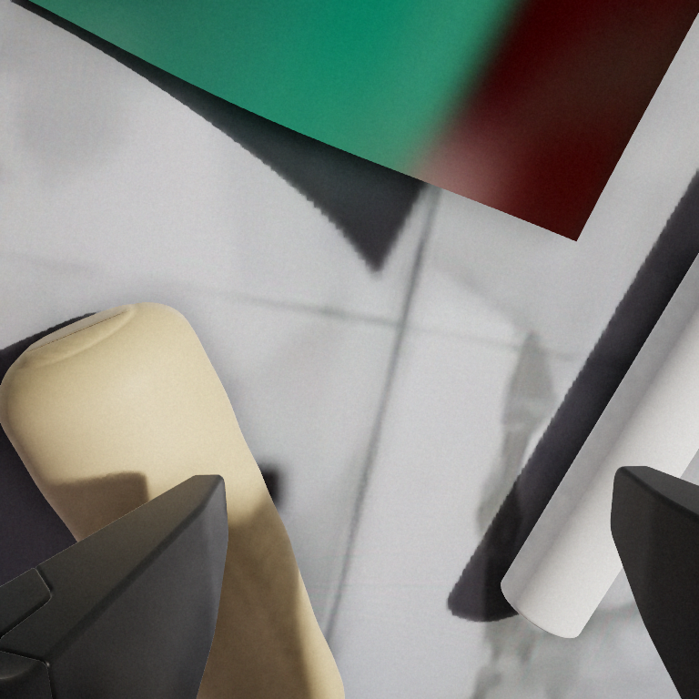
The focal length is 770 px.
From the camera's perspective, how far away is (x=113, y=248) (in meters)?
0.142

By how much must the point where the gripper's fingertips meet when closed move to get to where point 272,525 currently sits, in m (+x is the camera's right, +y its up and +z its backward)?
(-0.024, -0.010, -0.034)

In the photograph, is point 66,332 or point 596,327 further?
point 596,327

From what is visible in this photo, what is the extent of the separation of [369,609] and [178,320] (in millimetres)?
88

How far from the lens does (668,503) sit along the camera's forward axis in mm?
90

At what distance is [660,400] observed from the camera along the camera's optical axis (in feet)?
0.506

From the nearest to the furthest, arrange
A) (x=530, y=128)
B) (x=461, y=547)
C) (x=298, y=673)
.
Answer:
(x=530, y=128) < (x=298, y=673) < (x=461, y=547)

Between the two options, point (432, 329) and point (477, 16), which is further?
point (432, 329)

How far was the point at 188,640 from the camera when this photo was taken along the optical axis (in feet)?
0.287

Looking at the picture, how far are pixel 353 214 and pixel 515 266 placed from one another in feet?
0.117

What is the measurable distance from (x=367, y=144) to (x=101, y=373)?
57 mm

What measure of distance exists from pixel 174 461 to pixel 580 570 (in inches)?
3.56

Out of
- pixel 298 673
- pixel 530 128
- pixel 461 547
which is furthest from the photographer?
pixel 461 547

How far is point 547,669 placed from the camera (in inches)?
7.73

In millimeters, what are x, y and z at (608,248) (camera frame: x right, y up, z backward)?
(54, 21, -160)

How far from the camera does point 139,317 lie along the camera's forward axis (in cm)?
12.7

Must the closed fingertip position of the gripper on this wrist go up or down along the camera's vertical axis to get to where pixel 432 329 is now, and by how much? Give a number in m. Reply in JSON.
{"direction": "up", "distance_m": 0.027}

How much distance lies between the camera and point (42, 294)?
0.467 feet

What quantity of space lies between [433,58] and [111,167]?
59mm

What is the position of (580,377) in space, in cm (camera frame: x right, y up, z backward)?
(5.1, -0.6, -16.9)

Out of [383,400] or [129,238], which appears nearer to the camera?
[129,238]

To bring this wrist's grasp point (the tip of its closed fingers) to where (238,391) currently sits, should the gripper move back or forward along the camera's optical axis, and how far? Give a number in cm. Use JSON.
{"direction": "forward", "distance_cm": 4.7}

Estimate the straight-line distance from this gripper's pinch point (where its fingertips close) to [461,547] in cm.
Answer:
7.5

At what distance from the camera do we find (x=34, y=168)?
135 mm

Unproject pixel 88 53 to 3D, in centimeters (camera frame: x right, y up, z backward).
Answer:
(-4.4, 5.0, -13.0)

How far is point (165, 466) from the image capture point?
123 mm

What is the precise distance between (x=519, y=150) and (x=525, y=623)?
4.76 inches
